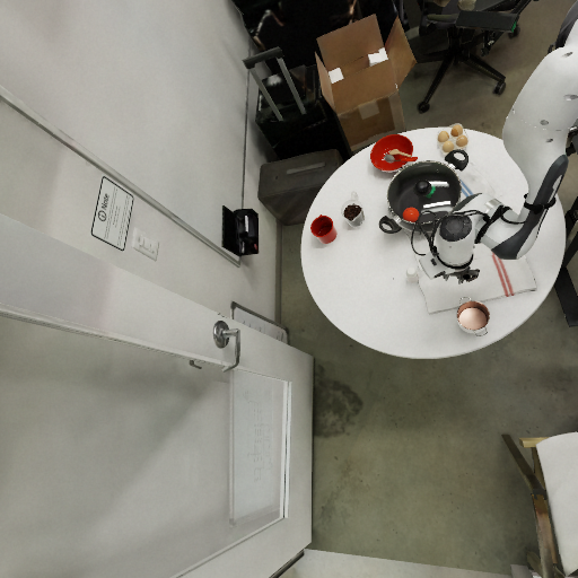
Tell me the depth offset from the small metal pot seen at (478, 317) to the red bowl seen at (378, 163). No need to be exact. -> 1 foot
How far is the spot at pixel (519, 290) away from the white chair seen at (553, 473)? No need to be exact. -> 2 feet
Checking: how far is the spot at pixel (181, 348) from my camera right now? No need to be exact. -> 4 feet
What's the distance from my viewpoint to the carton seen at (369, 106)? No need to be exact. -> 5 feet
